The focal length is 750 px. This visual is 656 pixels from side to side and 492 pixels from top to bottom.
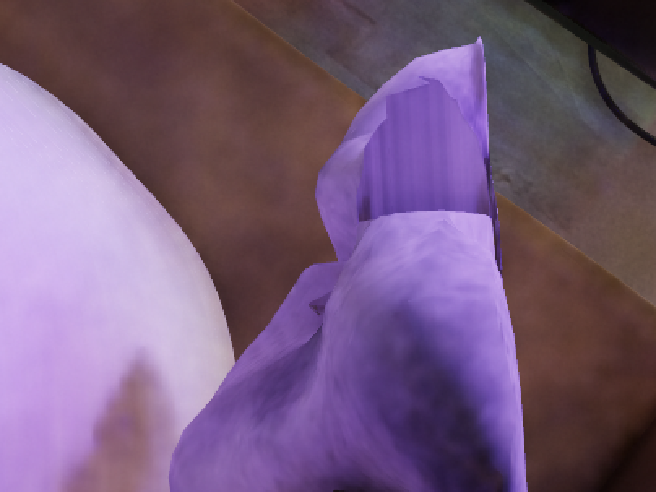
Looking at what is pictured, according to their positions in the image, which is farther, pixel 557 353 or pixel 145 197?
pixel 557 353

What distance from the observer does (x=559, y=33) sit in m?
0.901

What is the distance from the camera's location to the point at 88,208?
289mm

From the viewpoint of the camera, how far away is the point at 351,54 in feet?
3.018

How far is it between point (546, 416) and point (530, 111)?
53.5cm

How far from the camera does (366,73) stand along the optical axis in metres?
0.918

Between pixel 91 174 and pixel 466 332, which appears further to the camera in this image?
pixel 91 174

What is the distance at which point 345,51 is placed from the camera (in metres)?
0.920

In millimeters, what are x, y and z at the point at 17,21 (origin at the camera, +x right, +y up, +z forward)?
(-191, 138, 480)

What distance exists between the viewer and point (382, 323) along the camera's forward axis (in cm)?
11.4

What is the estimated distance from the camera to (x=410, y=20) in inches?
36.01

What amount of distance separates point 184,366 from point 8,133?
0.123 m

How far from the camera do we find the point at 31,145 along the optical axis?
0.278 m

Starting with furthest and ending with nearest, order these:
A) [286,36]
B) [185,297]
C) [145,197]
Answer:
[286,36] > [145,197] > [185,297]

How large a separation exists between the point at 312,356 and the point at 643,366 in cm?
36.2

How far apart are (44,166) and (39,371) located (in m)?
0.089

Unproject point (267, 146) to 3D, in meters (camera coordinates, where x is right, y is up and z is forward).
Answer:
(-0.037, 0.061, 0.469)

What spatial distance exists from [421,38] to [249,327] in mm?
568

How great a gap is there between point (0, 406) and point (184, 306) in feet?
0.537

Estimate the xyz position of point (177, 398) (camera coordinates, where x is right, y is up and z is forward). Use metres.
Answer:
(-0.063, -0.064, 0.317)

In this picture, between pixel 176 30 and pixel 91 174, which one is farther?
pixel 176 30

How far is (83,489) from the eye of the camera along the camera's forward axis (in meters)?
0.240

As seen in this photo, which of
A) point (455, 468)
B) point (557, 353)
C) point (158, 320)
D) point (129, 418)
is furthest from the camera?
point (557, 353)
